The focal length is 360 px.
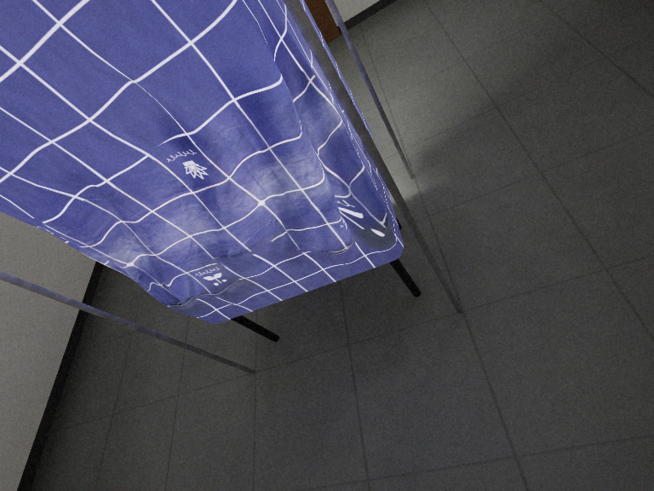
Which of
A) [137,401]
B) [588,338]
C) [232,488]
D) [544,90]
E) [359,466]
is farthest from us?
[137,401]

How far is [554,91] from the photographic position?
81.77 inches

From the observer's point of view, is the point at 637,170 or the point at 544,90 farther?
the point at 544,90

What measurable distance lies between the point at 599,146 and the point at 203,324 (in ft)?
8.34

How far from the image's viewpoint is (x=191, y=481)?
1927 mm

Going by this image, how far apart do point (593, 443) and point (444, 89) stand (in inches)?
86.55

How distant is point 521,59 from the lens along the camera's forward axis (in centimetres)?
232.6

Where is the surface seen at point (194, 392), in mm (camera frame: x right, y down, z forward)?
(-819, 908, 2223)

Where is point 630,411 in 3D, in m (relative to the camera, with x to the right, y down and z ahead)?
(1.059, 0.578, 1.254)

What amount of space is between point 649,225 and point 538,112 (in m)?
0.88

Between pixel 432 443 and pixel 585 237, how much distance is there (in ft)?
3.69

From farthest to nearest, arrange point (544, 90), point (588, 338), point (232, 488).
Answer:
point (544, 90) → point (232, 488) → point (588, 338)

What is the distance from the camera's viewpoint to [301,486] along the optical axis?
164.8 centimetres

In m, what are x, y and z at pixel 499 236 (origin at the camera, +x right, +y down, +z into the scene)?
(0.862, -0.045, 1.797)

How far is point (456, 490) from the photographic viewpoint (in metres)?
1.37

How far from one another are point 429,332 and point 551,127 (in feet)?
4.33

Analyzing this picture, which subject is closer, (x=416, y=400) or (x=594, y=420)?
(x=594, y=420)

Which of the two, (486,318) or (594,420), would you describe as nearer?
(594,420)

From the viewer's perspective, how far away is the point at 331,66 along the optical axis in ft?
2.32

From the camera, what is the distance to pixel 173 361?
2.45m

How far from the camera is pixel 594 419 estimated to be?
4.221ft

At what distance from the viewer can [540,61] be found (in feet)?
7.35

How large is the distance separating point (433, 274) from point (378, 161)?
110.7 cm
